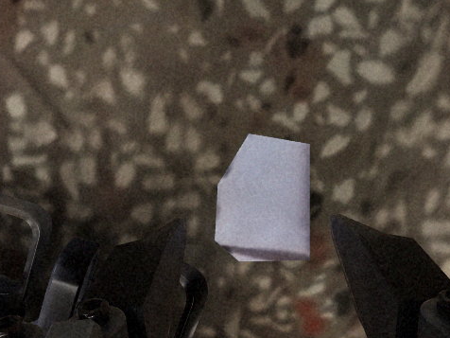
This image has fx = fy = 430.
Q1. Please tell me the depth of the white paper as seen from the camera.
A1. 15.4cm

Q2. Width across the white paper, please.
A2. 3.3cm

